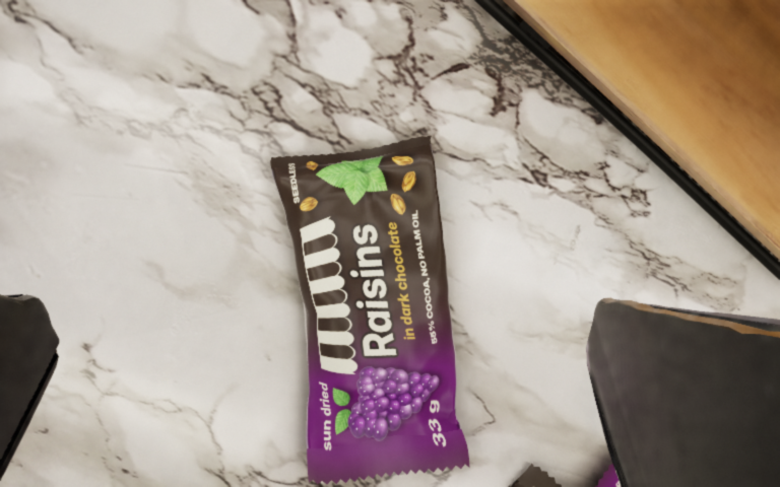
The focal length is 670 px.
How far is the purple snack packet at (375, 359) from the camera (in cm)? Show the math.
Actual size ≈ 12.1 cm
Opposite edges: (351, 152), (390, 476)
Apparent size = √((390 - 351)² + (476 - 152)²) = 326 px
Depth = focal length · actual size / apparent size = 670 · 12.1 / 326 = 24.9 cm
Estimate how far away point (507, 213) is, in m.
0.266
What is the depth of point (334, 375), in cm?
24.6
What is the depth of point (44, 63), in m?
0.248
